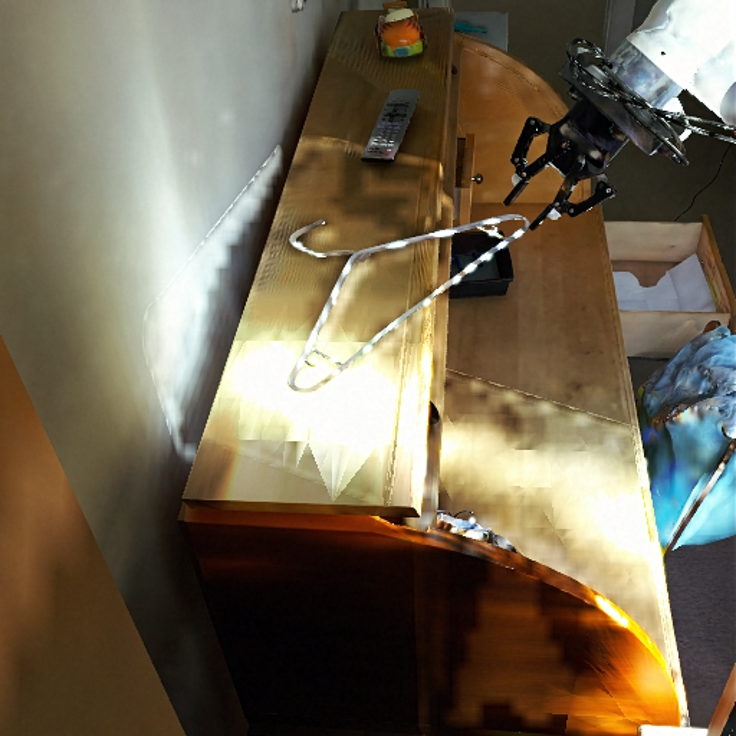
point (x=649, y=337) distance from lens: 1.78 m.
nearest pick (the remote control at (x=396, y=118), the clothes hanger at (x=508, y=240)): The clothes hanger.
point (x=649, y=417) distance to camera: 1.56 m.
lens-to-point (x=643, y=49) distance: 0.94 m.
